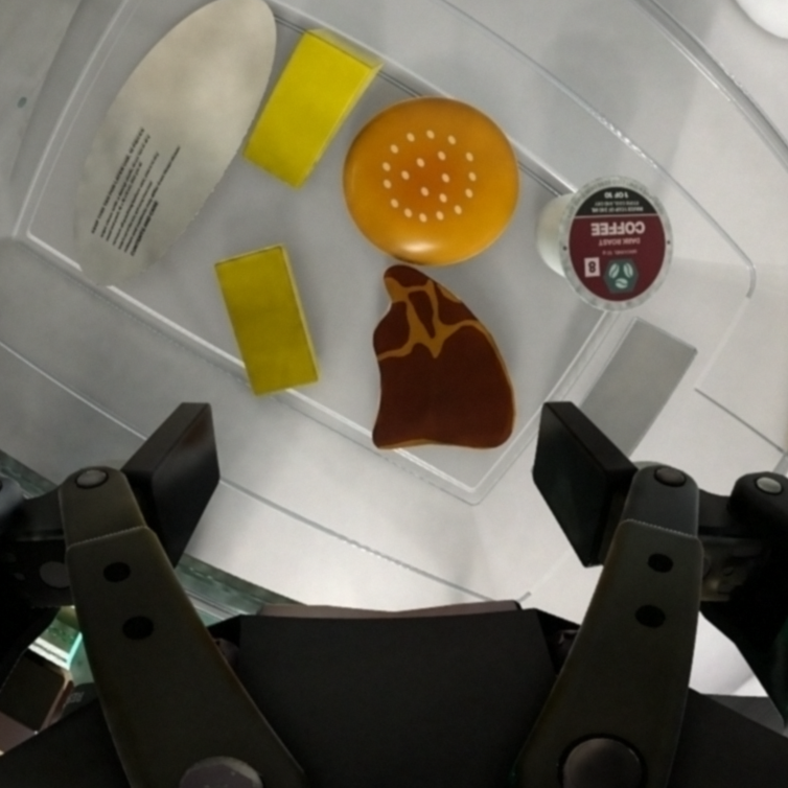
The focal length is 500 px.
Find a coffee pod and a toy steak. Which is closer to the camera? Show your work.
Coffee pod: pixel (625, 224), depth ≈ 15.8 cm
Toy steak: pixel (425, 353), depth ≈ 20.7 cm
Depths: 15.8 < 20.7
Answer: coffee pod
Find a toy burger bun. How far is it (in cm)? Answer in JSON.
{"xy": [441, 190], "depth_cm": 18.2}
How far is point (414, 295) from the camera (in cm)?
20.1
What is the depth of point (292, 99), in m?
0.173
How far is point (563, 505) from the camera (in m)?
0.096
